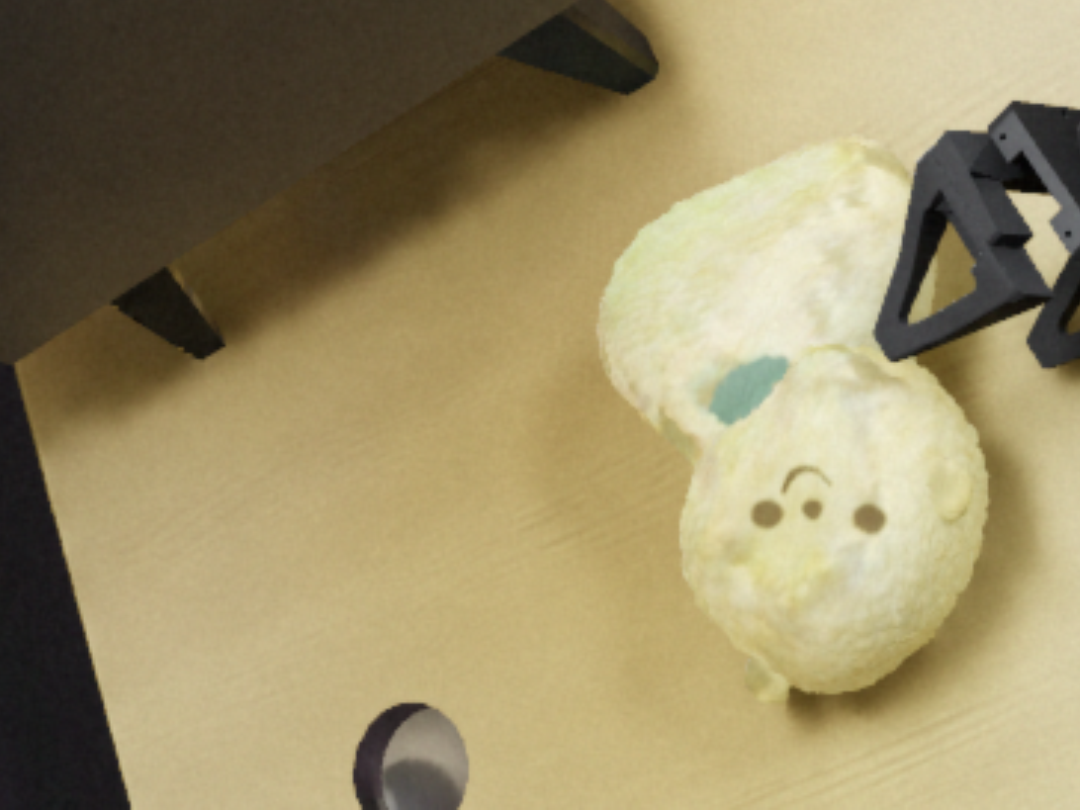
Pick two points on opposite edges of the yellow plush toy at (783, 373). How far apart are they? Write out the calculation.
Physical size ≈ 20.3 cm
Endpoints: (734, 178), (862, 687)
Size in pixels = √((862 − 734)² + (687 − 178)²) = 525 px
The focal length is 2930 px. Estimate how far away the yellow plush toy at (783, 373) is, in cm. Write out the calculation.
Distance from the camera = focal length × physical size / size in pixels = 2930 × 20.3 / 525 = 113.3 cm
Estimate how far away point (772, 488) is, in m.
1.106
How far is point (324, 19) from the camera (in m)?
1.128
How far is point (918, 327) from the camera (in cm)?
106.5
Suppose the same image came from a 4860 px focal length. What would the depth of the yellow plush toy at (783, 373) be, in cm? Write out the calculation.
Distance from the camera = focal length × physical size / size in pixels = 4860 × 20.3 / 525 = 187.9 cm
